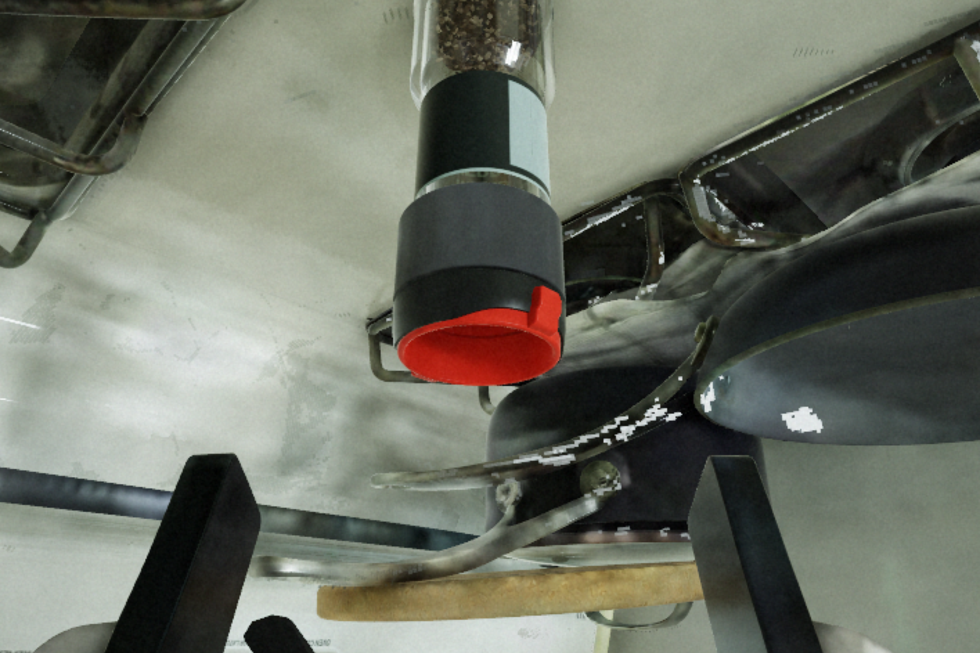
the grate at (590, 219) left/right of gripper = right
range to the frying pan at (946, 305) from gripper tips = 0.269 m
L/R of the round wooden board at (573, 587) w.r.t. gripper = right
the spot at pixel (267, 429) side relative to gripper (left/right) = left
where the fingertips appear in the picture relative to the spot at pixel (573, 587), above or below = above
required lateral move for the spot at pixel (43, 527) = left
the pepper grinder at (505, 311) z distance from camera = 0.139 m
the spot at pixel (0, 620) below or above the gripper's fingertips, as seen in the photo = below
